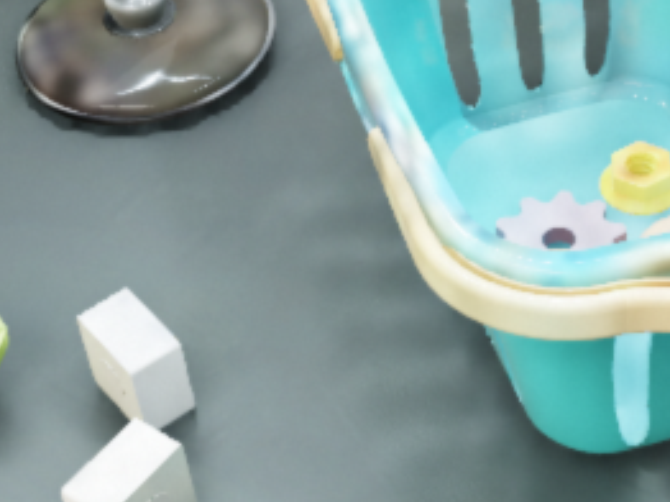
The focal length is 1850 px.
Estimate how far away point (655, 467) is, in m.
0.66
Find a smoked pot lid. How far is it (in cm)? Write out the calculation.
Pixel: (175, 16)
Endpoints: (17, 39), (272, 39)
Apparent size = 272 − 17 = 255 px
Actual size ≈ 11.6 cm
Depth = focal length × actual size ÷ apparent size = 1850 × 11.6 ÷ 255 = 84.2 cm
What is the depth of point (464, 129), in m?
0.79
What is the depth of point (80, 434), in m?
0.68
